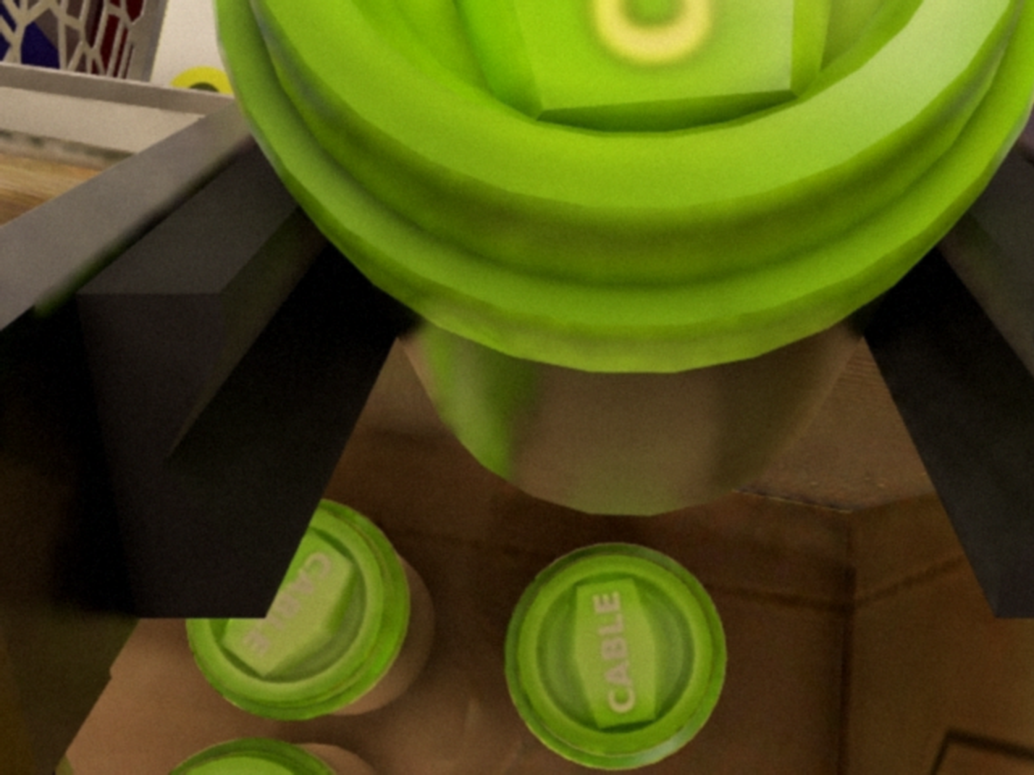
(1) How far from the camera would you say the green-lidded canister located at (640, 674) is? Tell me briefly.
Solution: 281 mm or so.
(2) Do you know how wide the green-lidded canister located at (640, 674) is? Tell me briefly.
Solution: 51 mm, roughly.
